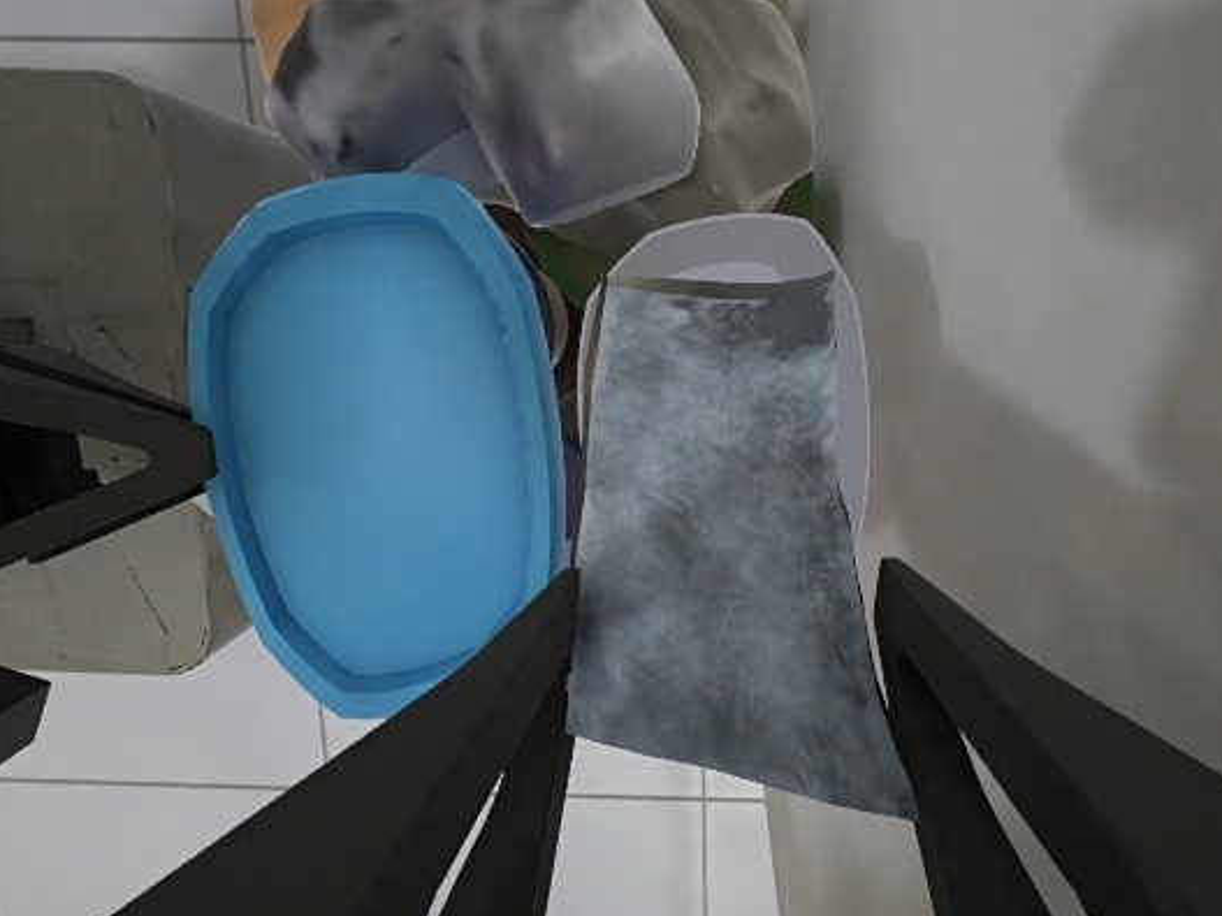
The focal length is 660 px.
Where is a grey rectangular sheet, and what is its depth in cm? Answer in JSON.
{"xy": [750, 504], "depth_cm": 12.0}
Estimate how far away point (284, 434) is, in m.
0.192
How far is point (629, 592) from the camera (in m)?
0.111
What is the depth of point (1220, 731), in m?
0.087
